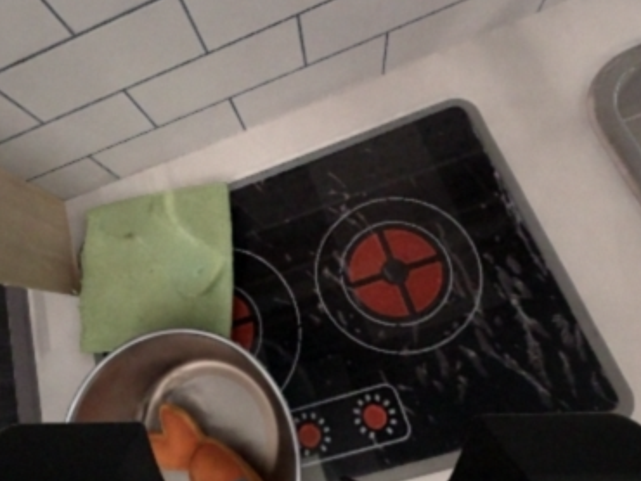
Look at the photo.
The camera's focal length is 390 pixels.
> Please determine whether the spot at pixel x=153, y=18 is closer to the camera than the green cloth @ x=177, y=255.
yes
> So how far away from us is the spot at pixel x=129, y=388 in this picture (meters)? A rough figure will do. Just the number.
0.21
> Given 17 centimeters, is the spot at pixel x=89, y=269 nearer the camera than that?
no
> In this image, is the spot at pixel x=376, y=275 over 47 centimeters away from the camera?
no
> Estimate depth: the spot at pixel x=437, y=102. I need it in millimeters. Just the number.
262
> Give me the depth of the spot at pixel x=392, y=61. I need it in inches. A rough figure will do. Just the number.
10
